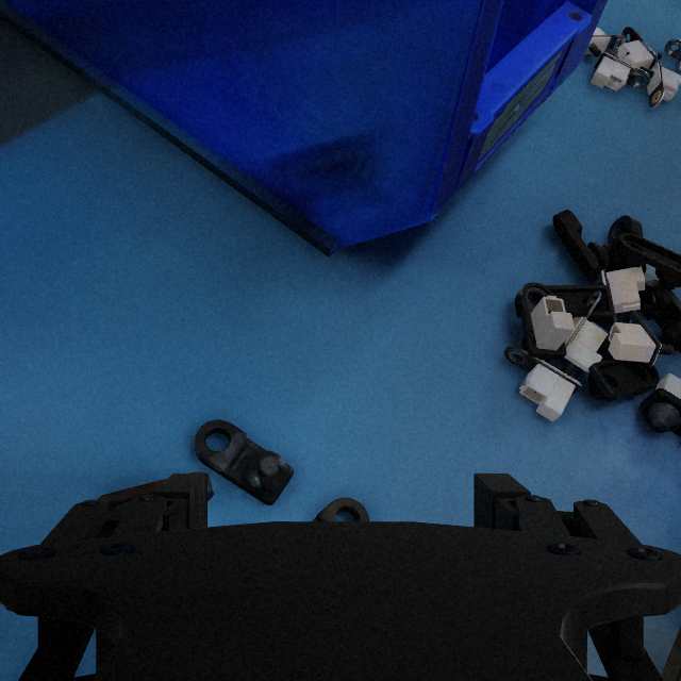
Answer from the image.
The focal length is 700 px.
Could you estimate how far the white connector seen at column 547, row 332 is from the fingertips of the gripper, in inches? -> Around 9 in
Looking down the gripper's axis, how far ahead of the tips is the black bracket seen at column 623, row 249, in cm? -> Around 24 cm
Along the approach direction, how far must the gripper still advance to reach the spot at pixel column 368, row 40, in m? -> Around 0.13 m
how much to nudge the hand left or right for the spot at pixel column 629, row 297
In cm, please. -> Right by 16 cm
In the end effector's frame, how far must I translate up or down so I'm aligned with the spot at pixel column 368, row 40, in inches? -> Up by 6 in
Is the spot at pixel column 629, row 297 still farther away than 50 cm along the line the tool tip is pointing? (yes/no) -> No
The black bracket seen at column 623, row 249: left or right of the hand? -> Right
